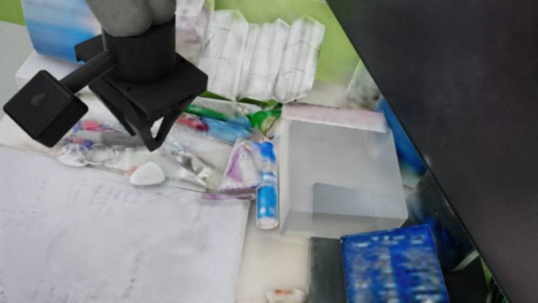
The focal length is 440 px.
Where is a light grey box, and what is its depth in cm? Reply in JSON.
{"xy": [365, 193], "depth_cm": 46.4}
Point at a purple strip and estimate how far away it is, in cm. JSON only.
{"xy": [240, 197], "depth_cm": 49.2}
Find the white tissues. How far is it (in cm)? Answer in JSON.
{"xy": [291, 56], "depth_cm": 53.1}
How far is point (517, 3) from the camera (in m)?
0.269
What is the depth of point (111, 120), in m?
0.516
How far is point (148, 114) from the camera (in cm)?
34.4
